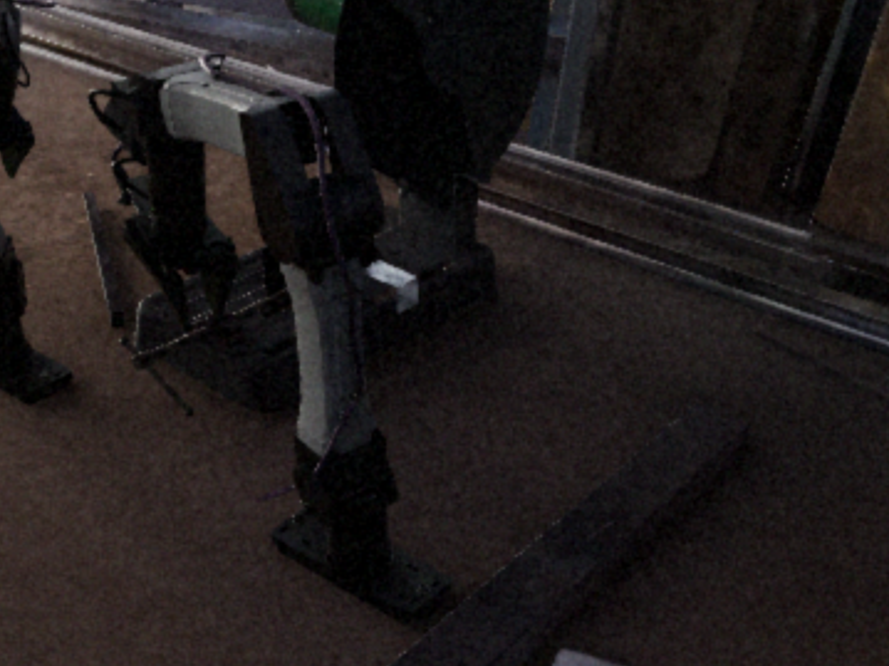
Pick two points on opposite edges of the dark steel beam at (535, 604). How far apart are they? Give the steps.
True size ~ 8.3 cm
Opposite edges: (502, 567), (557, 629)
Size in the image = sqrt((557 - 502)**2 + (629 - 567)**2) = 83 px
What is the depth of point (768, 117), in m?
1.946
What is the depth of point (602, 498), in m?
1.310
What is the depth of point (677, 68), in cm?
201.2
